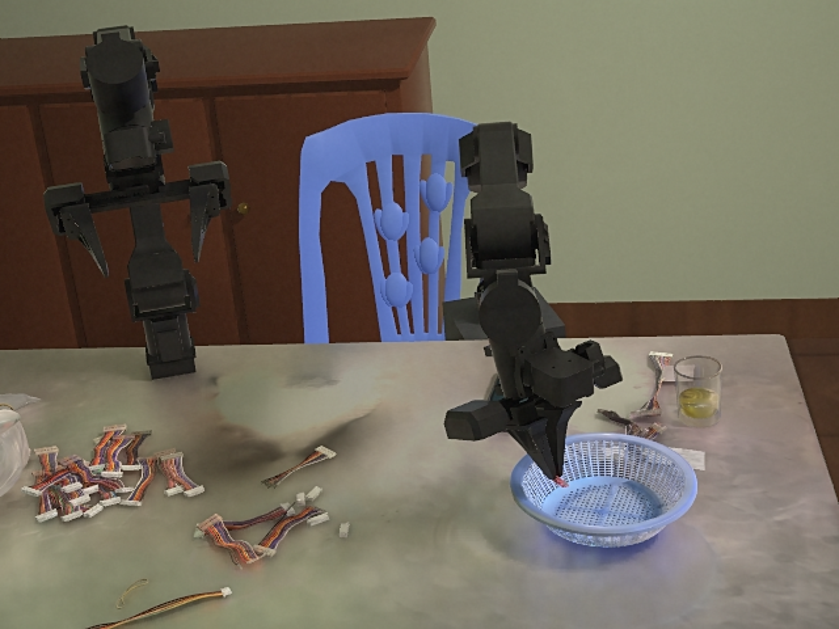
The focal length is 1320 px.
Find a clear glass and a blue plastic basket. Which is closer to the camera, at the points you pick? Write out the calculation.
Clear glass: at (700, 396), depth ≈ 150.1 cm
Blue plastic basket: at (570, 530), depth ≈ 128.3 cm
Depths: 128.3 < 150.1
Answer: blue plastic basket
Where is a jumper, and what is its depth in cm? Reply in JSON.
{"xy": [102, 480], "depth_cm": 150.6}
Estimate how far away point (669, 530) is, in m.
1.345
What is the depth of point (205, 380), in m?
1.733
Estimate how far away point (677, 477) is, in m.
1.373
